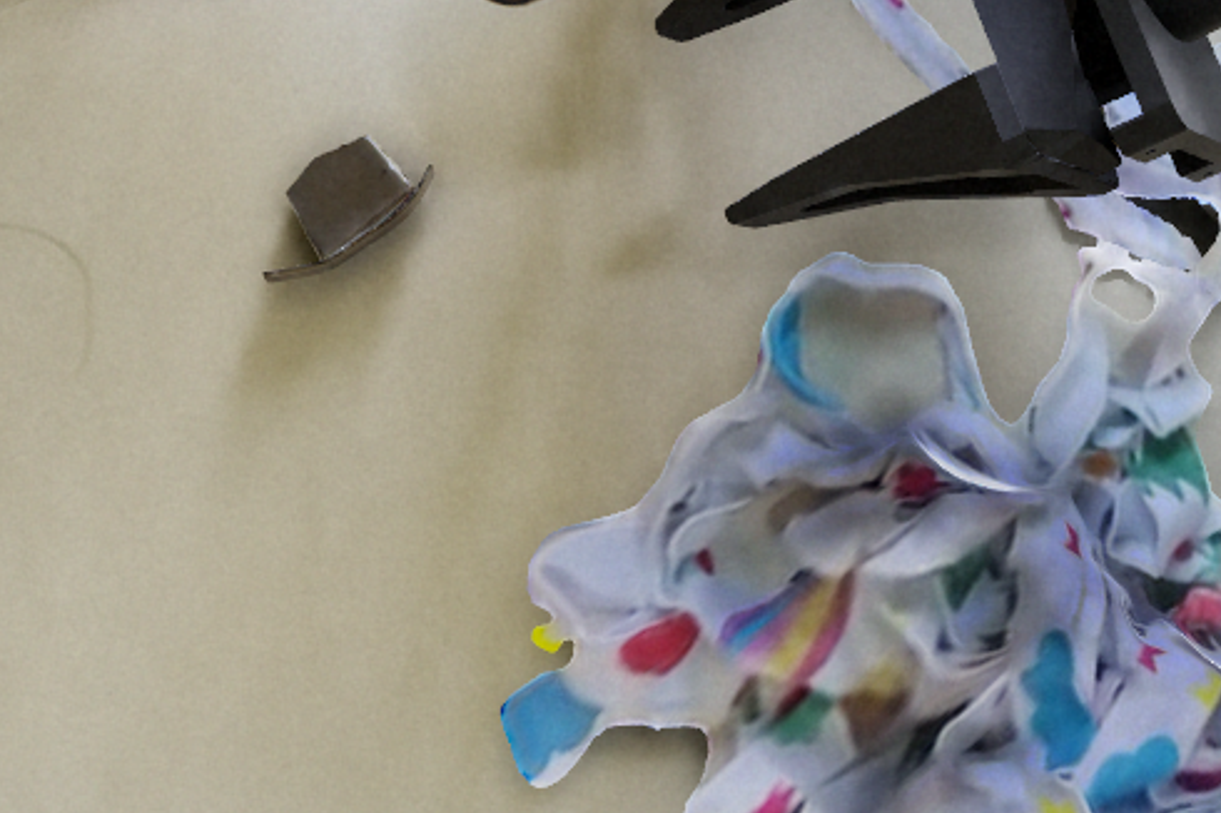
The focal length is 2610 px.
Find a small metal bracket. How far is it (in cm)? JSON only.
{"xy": [365, 195], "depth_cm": 62.1}
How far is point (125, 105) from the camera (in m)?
0.64
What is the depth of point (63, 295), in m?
0.63
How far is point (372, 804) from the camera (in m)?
0.59
